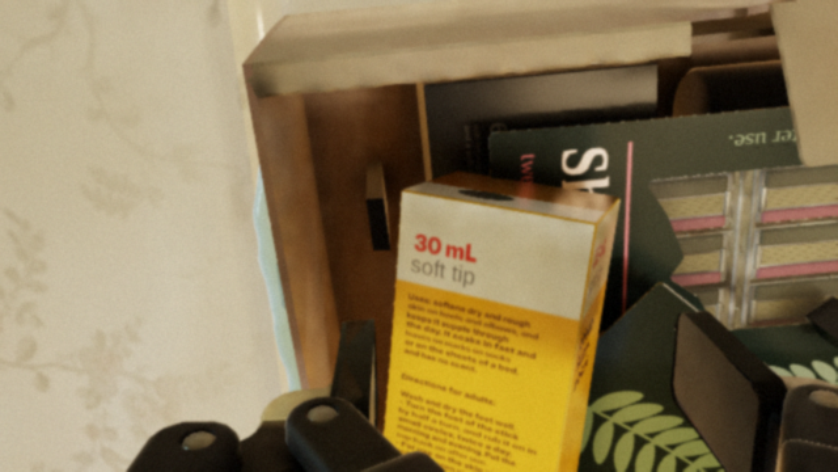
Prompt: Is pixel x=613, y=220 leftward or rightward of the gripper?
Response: right

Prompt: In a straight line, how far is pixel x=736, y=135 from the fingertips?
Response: 9.4 cm

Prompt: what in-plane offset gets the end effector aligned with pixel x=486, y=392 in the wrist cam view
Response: left by 0.6 cm, down by 1.9 cm

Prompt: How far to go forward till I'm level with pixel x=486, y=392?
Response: 0.9 cm

